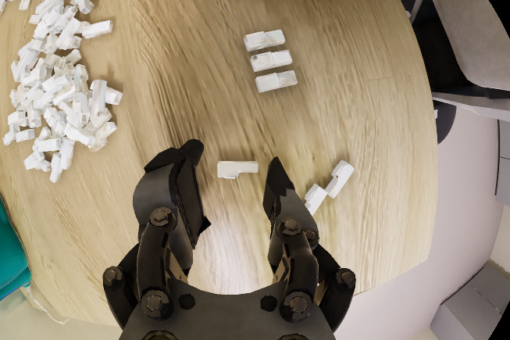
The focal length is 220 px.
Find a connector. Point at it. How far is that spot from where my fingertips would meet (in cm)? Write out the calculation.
Where the fingertips would meet: at (235, 168), depth ≈ 13.1 cm
Connector: at (237, 167), depth ≈ 13.5 cm
Forward = object depth - fingertip depth = 13.5 - 13.1 = 0.4 cm
Right of the fingertips ≈ 0.2 cm
Down from the fingertips ≈ 0.0 cm
Distance = √(forward² + right² + down²) = √(0.4² + 0.2² + 0.0²) = 0.4 cm
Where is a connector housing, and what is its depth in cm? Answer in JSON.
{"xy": [62, 21], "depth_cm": 10.8}
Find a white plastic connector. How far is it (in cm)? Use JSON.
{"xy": [288, 80], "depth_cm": 12.5}
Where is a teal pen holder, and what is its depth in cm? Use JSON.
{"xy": [6, 263], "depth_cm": 14.6}
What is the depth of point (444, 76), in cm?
28.9
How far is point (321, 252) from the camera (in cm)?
8.2
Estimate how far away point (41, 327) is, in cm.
21.2
